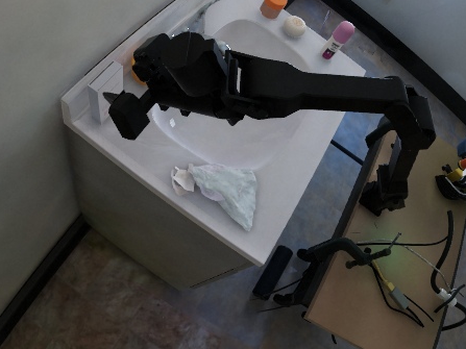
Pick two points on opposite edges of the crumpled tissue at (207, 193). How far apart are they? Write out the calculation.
True size ≈ 15.2 cm
Edge pixels: (174, 189), (255, 199)
Size in the image = √((255 - 174)² + (199 - 189)²) = 82 px
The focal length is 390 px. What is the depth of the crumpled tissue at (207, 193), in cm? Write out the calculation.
Distance from the camera = focal length × true size / size in the image = 390 × 15.2 / 82 = 72.3 cm
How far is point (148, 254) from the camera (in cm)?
117.8
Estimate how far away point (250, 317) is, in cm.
144.9
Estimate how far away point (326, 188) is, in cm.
184.0
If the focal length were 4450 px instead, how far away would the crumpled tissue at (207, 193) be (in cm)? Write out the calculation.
Distance from the camera = focal length × true size / size in the image = 4450 × 15.2 / 82 = 824.9 cm
